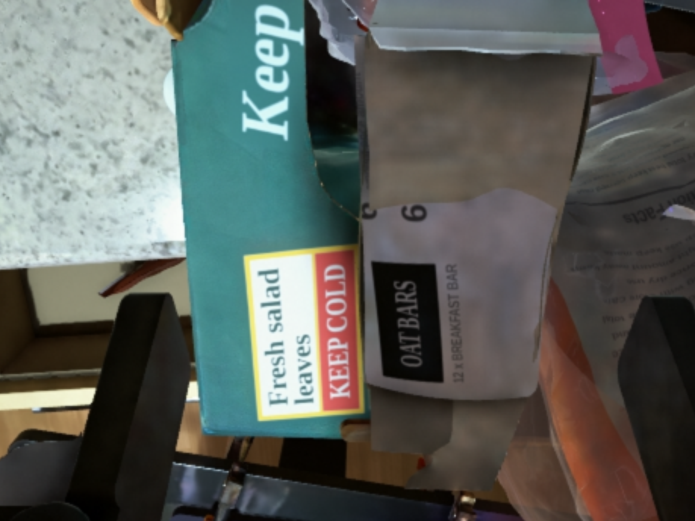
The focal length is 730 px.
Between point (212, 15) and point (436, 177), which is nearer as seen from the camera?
point (436, 177)

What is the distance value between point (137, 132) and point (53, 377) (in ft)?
0.90

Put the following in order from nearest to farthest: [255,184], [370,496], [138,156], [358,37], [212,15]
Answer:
1. [358,37]
2. [212,15]
3. [255,184]
4. [138,156]
5. [370,496]

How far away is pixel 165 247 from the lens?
0.60 meters

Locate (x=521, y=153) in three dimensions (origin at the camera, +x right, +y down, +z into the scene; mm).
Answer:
(43, -26, 180)

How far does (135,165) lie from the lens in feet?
1.91

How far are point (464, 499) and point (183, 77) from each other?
0.51 meters

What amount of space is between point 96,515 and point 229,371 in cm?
22.4

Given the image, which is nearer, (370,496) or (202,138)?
(202,138)

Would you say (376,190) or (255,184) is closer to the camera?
(376,190)

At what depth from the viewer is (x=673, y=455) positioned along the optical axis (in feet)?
0.35

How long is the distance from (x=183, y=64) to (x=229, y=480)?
1.471 feet

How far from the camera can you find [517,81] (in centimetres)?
17.0

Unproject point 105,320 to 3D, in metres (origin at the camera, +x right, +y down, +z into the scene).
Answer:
(-0.254, 0.063, 0.774)

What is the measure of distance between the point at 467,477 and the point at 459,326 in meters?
0.05

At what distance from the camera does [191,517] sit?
2.253ft

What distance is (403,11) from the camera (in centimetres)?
17.7

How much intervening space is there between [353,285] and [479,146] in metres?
0.13

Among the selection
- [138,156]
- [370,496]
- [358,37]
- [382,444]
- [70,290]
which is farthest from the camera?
[70,290]

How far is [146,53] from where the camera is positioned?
0.55 metres

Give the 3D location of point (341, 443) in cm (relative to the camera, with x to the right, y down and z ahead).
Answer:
(-0.7, 21.0, 84.3)

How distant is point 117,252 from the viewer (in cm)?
60.8

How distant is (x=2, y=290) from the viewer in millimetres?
722
